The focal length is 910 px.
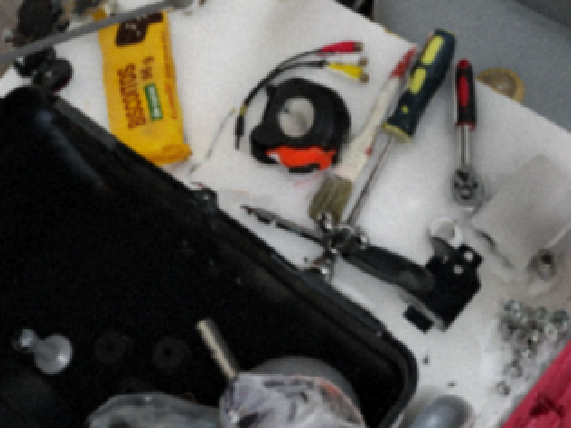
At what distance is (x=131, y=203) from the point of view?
0.85 metres

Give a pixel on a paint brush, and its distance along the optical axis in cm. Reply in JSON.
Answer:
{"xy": [346, 170], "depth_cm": 80.6}

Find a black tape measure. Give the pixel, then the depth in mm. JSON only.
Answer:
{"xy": [317, 118], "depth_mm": 796}

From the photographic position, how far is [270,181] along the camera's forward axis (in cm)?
83.5

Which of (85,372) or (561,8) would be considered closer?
(85,372)

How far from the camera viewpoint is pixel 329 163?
0.81 meters

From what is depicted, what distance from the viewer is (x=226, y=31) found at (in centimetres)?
90.8

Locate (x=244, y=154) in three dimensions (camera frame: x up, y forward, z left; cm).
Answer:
(5.6, 85.2, 3.8)

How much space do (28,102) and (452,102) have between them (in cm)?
36.8

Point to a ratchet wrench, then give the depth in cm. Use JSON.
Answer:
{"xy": [474, 195], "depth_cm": 76.0}

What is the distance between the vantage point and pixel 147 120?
0.86m

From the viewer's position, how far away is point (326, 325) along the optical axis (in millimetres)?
684

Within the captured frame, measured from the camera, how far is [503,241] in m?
0.74

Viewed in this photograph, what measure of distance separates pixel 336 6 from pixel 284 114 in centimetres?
15.4

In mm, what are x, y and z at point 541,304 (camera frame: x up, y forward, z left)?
(-74, 733, -209)

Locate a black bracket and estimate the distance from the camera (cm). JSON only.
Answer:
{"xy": [434, 300], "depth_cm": 75.5}

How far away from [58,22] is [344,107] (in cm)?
26.7

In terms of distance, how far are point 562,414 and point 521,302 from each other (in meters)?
0.09

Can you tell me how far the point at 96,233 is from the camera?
856 millimetres

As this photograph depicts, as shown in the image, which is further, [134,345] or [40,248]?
[40,248]
